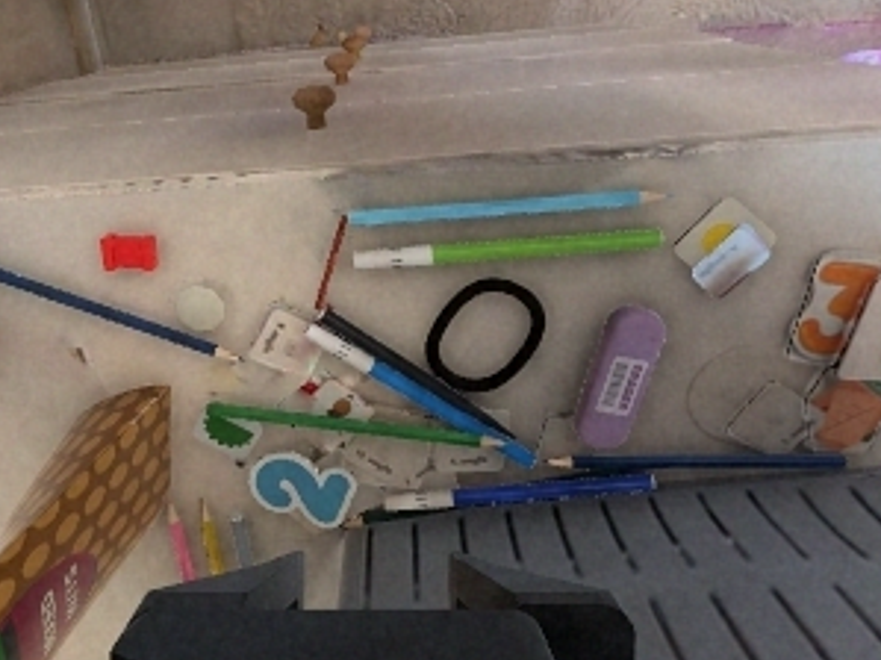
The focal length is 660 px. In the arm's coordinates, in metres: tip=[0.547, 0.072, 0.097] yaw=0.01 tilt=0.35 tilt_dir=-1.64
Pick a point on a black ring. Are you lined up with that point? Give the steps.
Black ring: at (520, 357)
Spot straight below the gripper: (384, 297)
Error right in the picture: about 0.074 m
Error up in the picture: about -0.032 m
Picture right, in the arm's axes = (cos(yaw), sin(yaw)) = (cos(0.01), sin(0.01)) = (1.000, 0.010)
Picture up, in the arm's axes = (-sin(yaw), cos(yaw)) = (-0.010, 1.000)
Move = error right * picture right + error up * picture up = 0.074 * (1.000, 0.010) + (-0.032) * (-0.010, 1.000) = (0.074, -0.031) m
New position = tip + move = (0.547, 0.072) + (0.074, -0.031) = (0.621, 0.041) m
Length of the move = sqrt(0.074^2 + (-0.031)^2) = 0.080 m
Lined up (within 0.02 m)? 0.080 >= 0.02, so no
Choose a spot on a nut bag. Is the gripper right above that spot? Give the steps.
Nut bag: at (33, 564)
Spot straight below the gripper: (384, 297)
Error right in the picture: about -0.143 m
Error up in the picture: about -0.067 m
Picture right, in the arm's axes = (cos(yaw), sin(yaw)) = (cos(0.01), sin(0.01)) = (1.000, 0.010)
Picture up, in the arm's axes = (-sin(yaw), cos(yaw)) = (-0.010, 1.000)
Move = error right * picture right + error up * picture up = -0.143 * (1.000, 0.010) + (-0.067) * (-0.010, 1.000) = (-0.142, -0.068) m
New position = tip + move = (0.547, 0.072) + (-0.142, -0.068) = (0.405, 0.004) m
Length of the move = sqrt((-0.142)^2 + (-0.068)^2) = 0.157 m
Lined up (within 0.02 m)? 0.157 >= 0.02, so no
